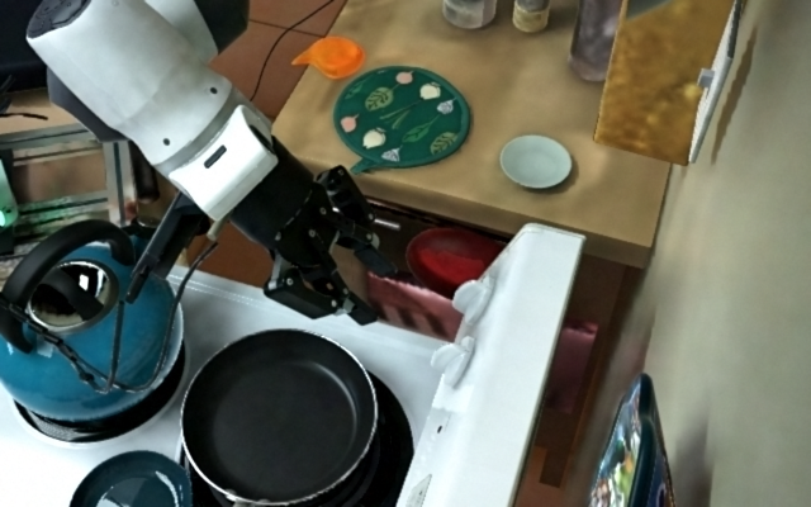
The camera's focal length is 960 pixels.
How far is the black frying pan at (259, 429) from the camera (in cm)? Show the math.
Actual size ≈ 20.6 cm
Opposite edges: (190, 461), (367, 372)
Size in the image = √((367 - 190)² + (461 - 372)²) = 198 px
Distance = focal length × actual size / size in the image = 960 × 20.6 / 198 = 99.9 cm
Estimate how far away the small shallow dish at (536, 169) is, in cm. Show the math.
Actual size ≈ 9.4 cm
Opposite edges: (500, 161), (571, 161)
Size in the image = 571 - 500 = 71 px
Distance = focal length × actual size / size in the image = 960 × 9.4 / 71 = 127.1 cm
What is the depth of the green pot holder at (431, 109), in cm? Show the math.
Actual size ≈ 18.8 cm
Opposite edges: (334, 124), (468, 108)
Size in the image = √((468 - 334)² + (124 - 108)²) = 135 px
Distance = focal length × actual size / size in the image = 960 × 18.8 / 135 = 133.7 cm
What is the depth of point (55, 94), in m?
0.746
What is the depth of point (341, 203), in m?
0.842
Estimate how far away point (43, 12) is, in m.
0.676
